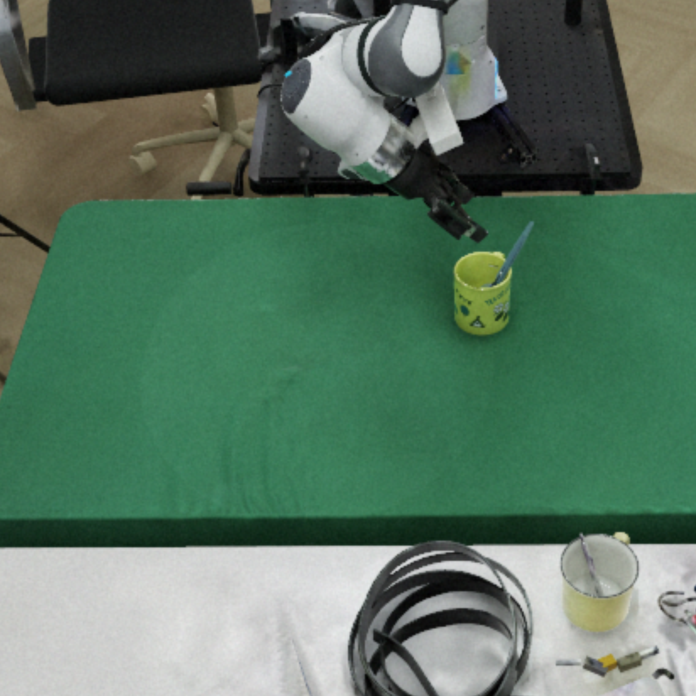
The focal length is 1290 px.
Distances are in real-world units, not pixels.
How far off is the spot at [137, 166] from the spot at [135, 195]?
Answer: 0.3 feet
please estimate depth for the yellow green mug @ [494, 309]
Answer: 6.3 feet
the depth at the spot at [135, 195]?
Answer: 11.5 feet
